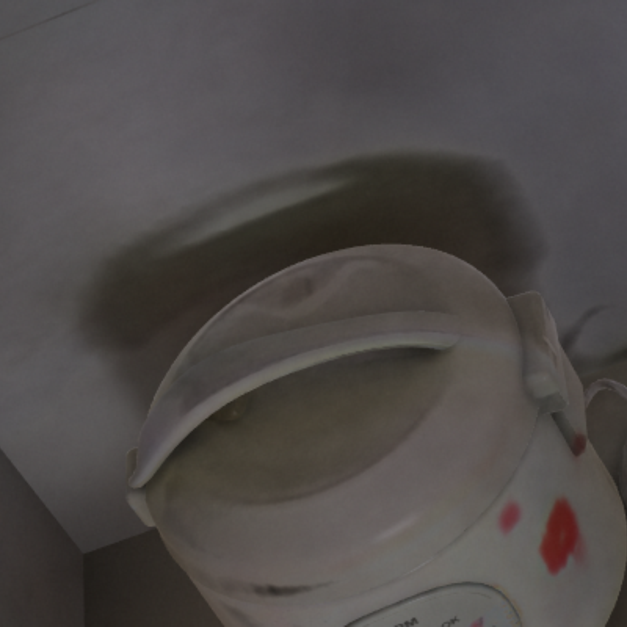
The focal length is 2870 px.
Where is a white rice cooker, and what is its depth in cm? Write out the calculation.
Location: (326, 472)
Edges: (139, 435), (587, 435)
Size in pixels = 587 - 139 = 448 px
True size ≈ 24.5 cm
Distance = focal length × true size / size in pixels = 2870 × 24.5 / 448 = 157.0 cm
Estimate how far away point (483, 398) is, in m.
1.512
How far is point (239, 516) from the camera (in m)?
1.516
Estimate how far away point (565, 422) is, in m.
1.571
